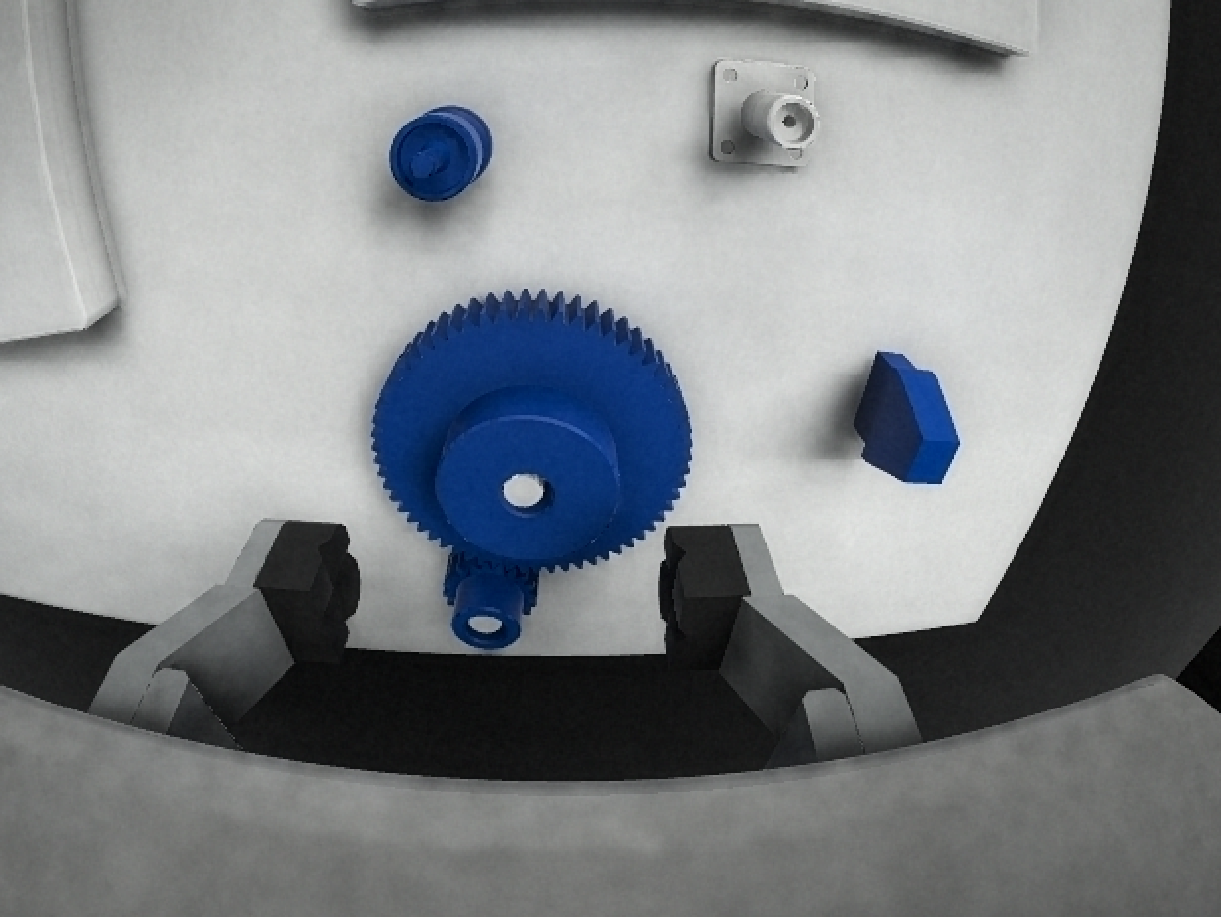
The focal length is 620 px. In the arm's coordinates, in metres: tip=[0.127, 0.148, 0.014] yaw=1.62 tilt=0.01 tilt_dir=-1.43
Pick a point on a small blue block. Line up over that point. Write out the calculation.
Small blue block: at (915, 408)
Going straight down, the gripper lands at: (510, 497)
Error right in the picture ≈ 0.073 m
Error up in the picture ≈ 0.020 m
Picture right, in the arm's axes = (cos(yaw), sin(yaw)) = (cos(1.62), sin(1.62)) = (-0.049, 0.999)
Picture up, in the arm's axes = (-sin(yaw), cos(yaw)) = (-0.999, -0.049)
Move = error right × picture right + error up × picture up = 0.073 × (-0.049, 0.999) + 0.020 × (-0.999, -0.049) = (-0.024, 0.072) m
Goal = tip + move = (0.127, 0.148) + (-0.024, 0.072) = (0.103, 0.220) m
Length of the move = √((-0.024)² + 0.072²) = 0.076 m
Lined up before the move (within 0.02 m)? 0.076 ≥ 0.02, so no
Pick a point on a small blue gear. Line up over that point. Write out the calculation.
Small blue gear: at (508, 589)
Going straight down, the gripper lands at: (510, 497)
Error right in the picture ≈ -0.003 m
Error up in the picture ≈ -0.031 m
Picture right, in the arm's axes = (cos(yaw), sin(yaw)) = (cos(1.62), sin(1.62)) = (-0.049, 0.999)
Picture up, in the arm's axes = (-sin(yaw), cos(yaw)) = (-0.999, -0.049)
Move = error right × picture right + error up × picture up = -0.003 × (-0.049, 0.999) + (-0.031) × (-0.999, -0.049) = (0.031, -0.001) m
Goal = tip + move = (0.127, 0.148) + (0.031, -0.001) = (0.158, 0.147) m
Length of the move = √(0.031² + (-0.001)²) = 0.031 m
Lined up before the move (within 0.02 m)? 0.031 ≥ 0.02, so no
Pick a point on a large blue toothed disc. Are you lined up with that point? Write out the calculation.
Large blue toothed disc: at (562, 374)
Going straight down, the gripper lands at: (510, 497)
Error right in the picture ≈ 0.009 m
Error up in the picture ≈ 0.021 m
Picture right, in the arm's axes = (cos(yaw), sin(yaw)) = (cos(1.62), sin(1.62)) = (-0.049, 0.999)
Picture up, in the arm's axes = (-sin(yaw), cos(yaw)) = (-0.999, -0.049)
Move = error right × picture right + error up × picture up = 0.009 × (-0.049, 0.999) + 0.021 × (-0.999, -0.049) = (-0.021, 0.008) m
Goal = tip + move = (0.127, 0.148) + (-0.021, 0.008) = (0.106, 0.156) m
Length of the move = √((-0.021)² + 0.008²) = 0.022 m
Lined up (within 0.02 m)? 0.022 ≥ 0.02, so no
